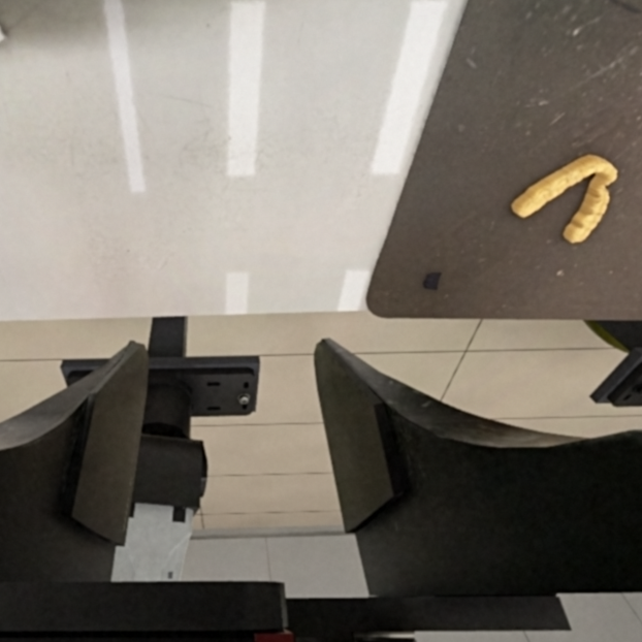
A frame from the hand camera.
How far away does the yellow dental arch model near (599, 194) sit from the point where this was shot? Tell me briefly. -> About 37.3 cm from the camera.
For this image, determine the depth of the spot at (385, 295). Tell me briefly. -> About 39.8 cm from the camera.
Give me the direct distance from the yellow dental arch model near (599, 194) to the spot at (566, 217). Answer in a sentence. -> That's roughly 2.5 cm.
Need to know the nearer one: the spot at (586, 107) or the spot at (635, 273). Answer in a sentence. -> The nearer one is the spot at (586, 107).
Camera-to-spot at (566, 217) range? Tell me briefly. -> Somewhere near 39.4 cm.
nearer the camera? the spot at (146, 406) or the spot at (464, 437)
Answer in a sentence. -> The spot at (464, 437) is nearer the lens.
